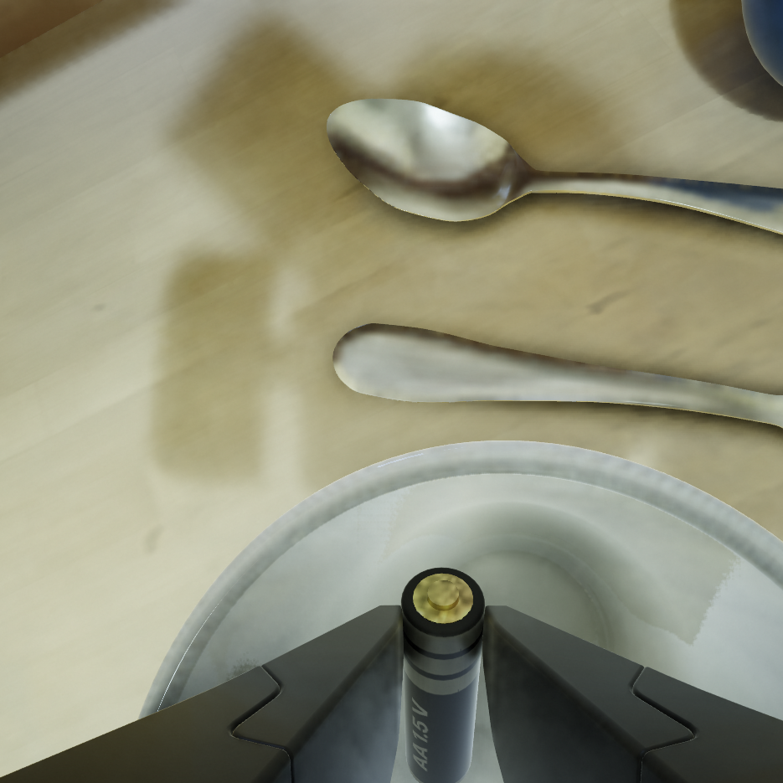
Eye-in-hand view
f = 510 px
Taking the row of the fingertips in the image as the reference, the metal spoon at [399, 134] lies above it.
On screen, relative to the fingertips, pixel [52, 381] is higher.
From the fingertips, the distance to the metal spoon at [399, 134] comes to 15.5 cm.
